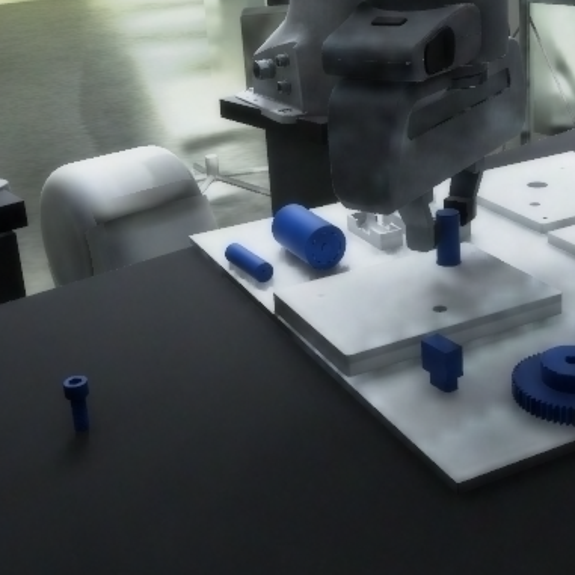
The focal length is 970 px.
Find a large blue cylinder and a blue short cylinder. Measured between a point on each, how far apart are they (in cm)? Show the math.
Large blue cylinder: pixel (289, 224), depth ≈ 70.7 cm
Blue short cylinder: pixel (453, 243), depth ≈ 64.3 cm
Offset in the image plane ≈ 11.1 cm
Depth offset = 70.7 − 64.3 = 6.4 cm
Total distance = √(offset in the image plane² + depth offset²) = √(11.1² + 6.4²) = 12.8 cm
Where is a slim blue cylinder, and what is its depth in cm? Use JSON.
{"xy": [264, 270], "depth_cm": 67.4}
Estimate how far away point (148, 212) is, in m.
0.91
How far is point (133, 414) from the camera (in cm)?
53.2
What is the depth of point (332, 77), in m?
1.06
